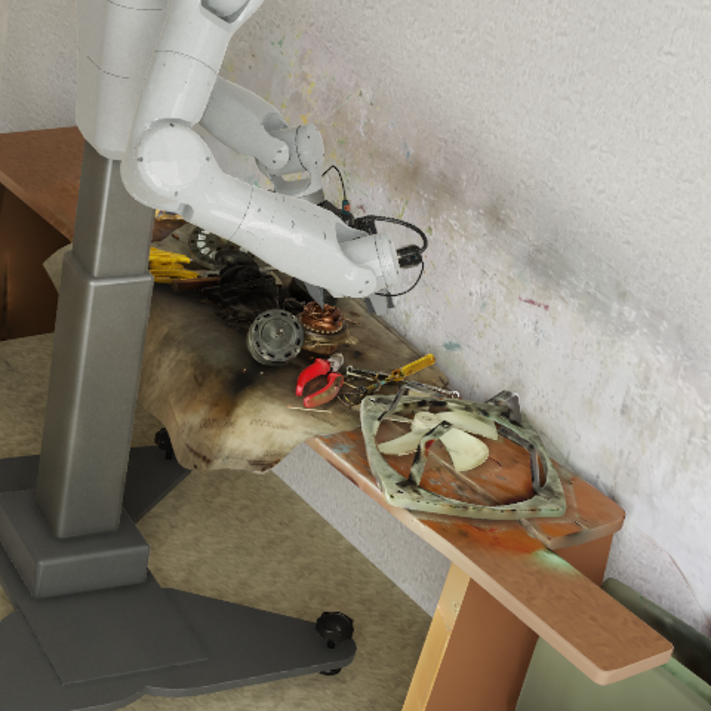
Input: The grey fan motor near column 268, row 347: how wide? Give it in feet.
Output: 0.3 ft.
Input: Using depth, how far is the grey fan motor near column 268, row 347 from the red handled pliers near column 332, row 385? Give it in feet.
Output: 0.4 ft.
